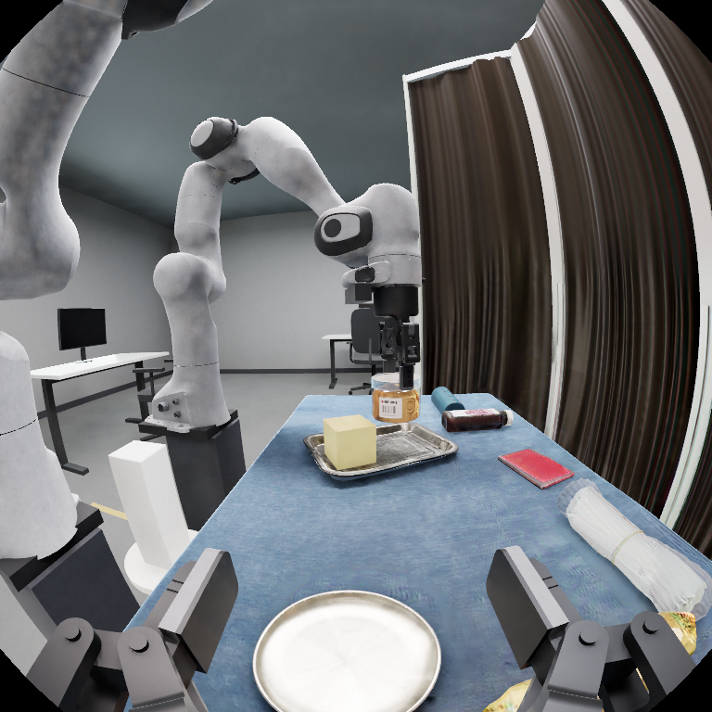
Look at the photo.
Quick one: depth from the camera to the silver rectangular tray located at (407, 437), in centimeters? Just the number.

63.0

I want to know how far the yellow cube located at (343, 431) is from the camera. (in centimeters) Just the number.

48.7

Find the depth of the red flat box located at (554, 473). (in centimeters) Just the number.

40.7

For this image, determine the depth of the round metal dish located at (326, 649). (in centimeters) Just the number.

16.9

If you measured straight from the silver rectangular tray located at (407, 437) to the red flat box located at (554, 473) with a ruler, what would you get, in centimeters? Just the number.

30.4

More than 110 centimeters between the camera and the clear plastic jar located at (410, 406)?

no

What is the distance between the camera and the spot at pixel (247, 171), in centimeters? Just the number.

64.0

